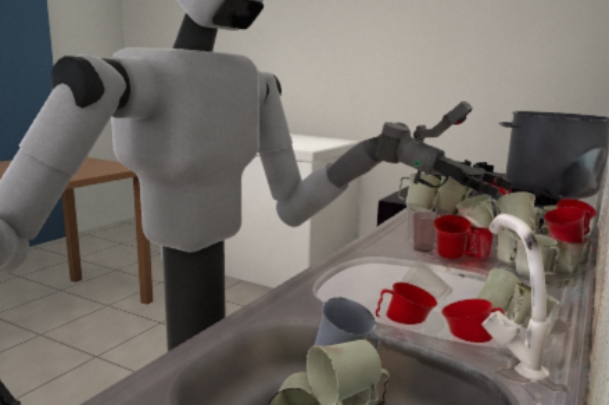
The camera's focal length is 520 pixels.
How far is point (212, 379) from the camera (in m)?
0.804
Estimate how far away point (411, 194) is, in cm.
135.2
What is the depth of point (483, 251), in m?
1.275
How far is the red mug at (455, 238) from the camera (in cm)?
136.2
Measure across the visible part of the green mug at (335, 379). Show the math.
True span ≈ 10.9 cm
Edge pixels: (309, 383), (381, 374)
Apparent span = sqrt((381 - 309)^2 + (383 - 374)^2) = 73 px
